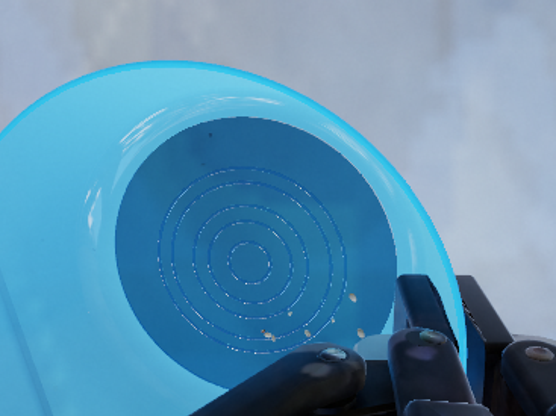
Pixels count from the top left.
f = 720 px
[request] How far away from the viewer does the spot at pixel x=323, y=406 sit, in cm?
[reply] About 11.2 centimeters from the camera.
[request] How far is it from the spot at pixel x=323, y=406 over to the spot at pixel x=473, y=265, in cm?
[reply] Looks like 12.2 centimeters.
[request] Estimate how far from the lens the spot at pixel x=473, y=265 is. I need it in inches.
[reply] About 8.7 inches from the camera.
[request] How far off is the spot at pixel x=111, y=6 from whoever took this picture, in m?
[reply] Somewhere near 0.228 meters.
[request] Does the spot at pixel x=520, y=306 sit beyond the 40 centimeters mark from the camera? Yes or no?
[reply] No.
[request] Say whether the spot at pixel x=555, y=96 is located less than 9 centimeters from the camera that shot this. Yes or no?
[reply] No.
